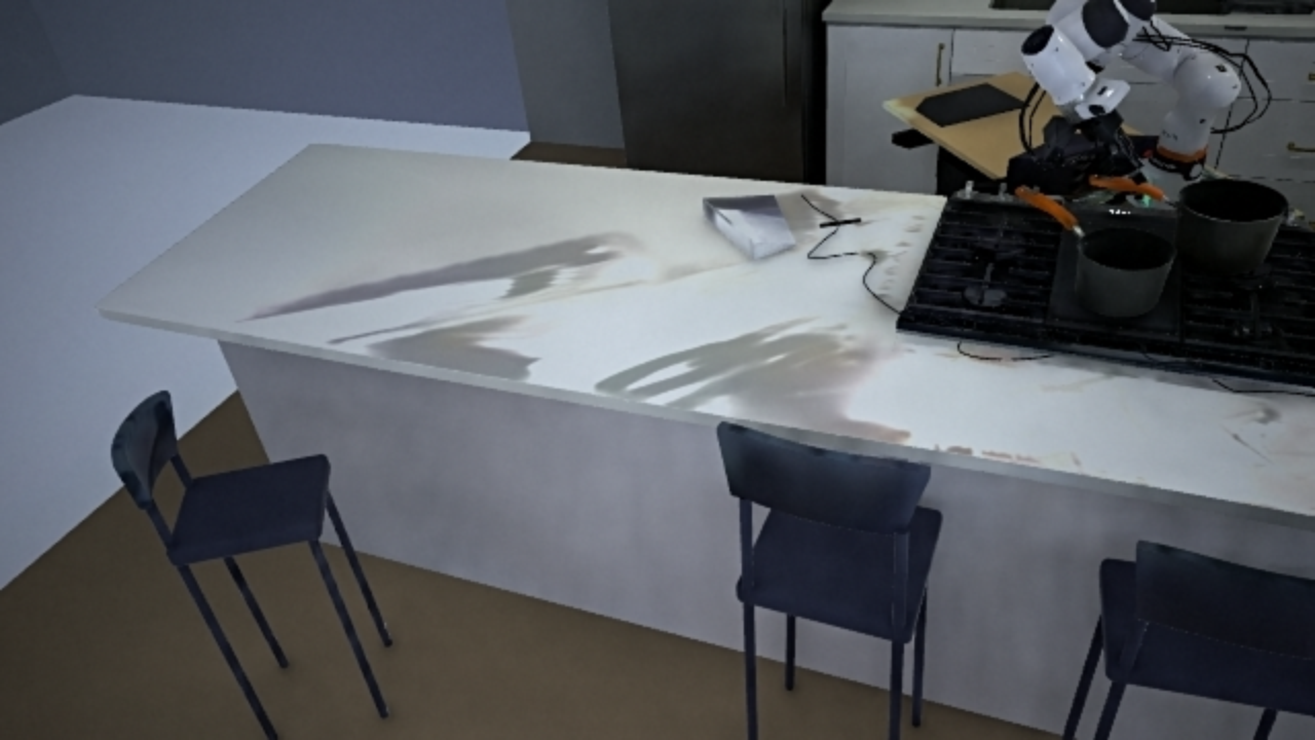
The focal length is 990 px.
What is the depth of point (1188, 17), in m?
3.218
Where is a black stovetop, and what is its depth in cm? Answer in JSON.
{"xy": [925, 292], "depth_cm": 201.0}
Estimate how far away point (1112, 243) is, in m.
1.927
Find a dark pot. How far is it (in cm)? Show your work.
Position in the image: (1240, 218)
Edges: (1186, 264), (1188, 185)
Apparent size = √((1188 - 1186)² + (264 - 185)²) = 79 px
True size ≈ 16.8 cm
Distance from the camera = focal length × true size / apparent size = 990 × 16.8 / 79 = 210.5 cm
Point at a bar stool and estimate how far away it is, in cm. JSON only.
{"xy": [849, 516], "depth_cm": 157.9}
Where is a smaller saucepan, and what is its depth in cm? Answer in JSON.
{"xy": [1110, 278], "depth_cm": 181.0}
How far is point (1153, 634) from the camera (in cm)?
162.9
